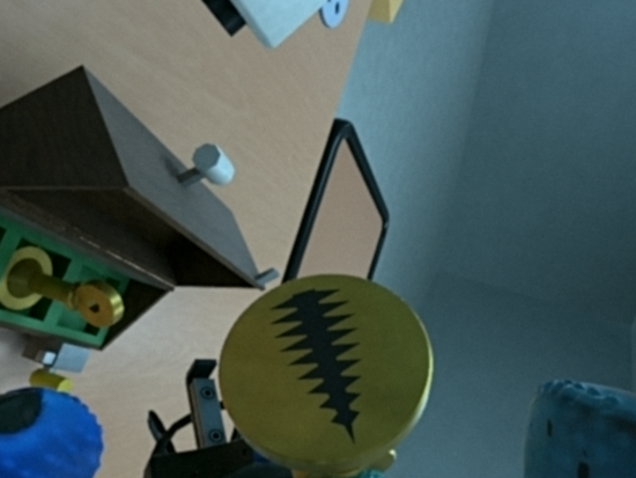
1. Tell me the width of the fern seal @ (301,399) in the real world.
About 0.040 meters
